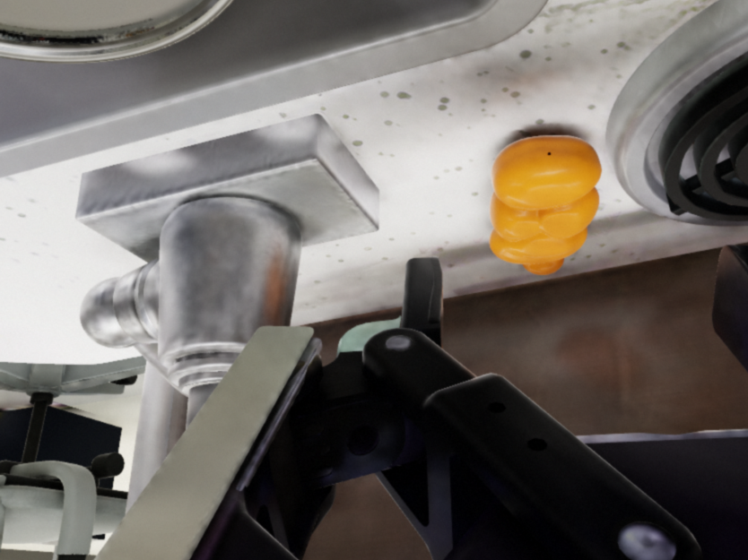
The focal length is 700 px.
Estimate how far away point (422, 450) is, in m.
0.122
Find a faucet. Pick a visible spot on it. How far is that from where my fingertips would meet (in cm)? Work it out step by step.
Where the fingertips would meet: at (574, 274), depth ≈ 17.1 cm
Faucet: at (288, 179), depth ≈ 22.4 cm
Ahead = object depth − fingertip depth = 22.4 − 17.1 = 5.3 cm
Right of the fingertips ≈ -8.3 cm
Down from the fingertips ≈ -2.7 cm
Distance = √(ahead² + right² + down²) = √(5.3² + (-8.3)² + (-2.7)²) = 10.2 cm
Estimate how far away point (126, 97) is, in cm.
21.5
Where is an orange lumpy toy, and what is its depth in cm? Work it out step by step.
Pixel: (541, 236)
Opposite edges: (489, 203), (598, 206)
Size in pixels = √((598 − 489)² + (206 − 203)²) = 109 px
Actual size ≈ 3.9 cm
Depth = focal length × actual size ÷ size in pixels = 700 × 3.9 ÷ 109 = 25.0 cm
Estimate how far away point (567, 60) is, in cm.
21.0
